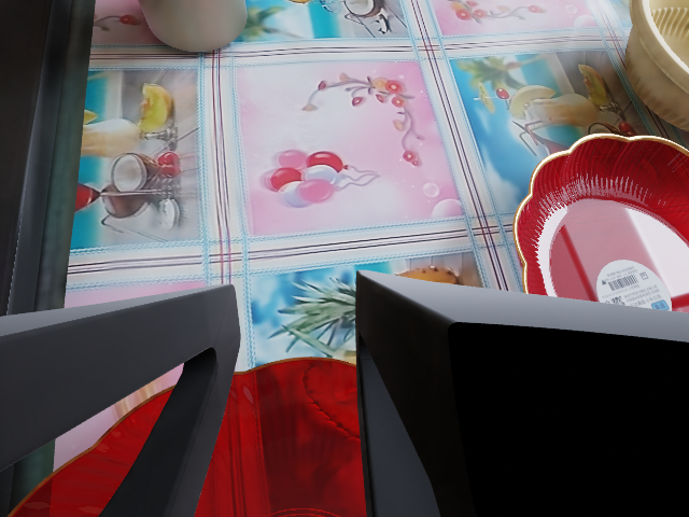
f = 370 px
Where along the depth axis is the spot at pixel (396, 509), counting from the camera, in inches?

roughly 1.9 inches

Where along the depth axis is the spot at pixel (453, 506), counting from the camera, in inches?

roughly 0.7 inches

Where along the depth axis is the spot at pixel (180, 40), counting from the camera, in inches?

roughly 9.4 inches

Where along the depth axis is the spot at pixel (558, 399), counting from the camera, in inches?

roughly 1.2 inches

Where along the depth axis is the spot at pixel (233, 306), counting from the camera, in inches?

roughly 3.0 inches

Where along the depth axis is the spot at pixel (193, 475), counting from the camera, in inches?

roughly 2.3 inches

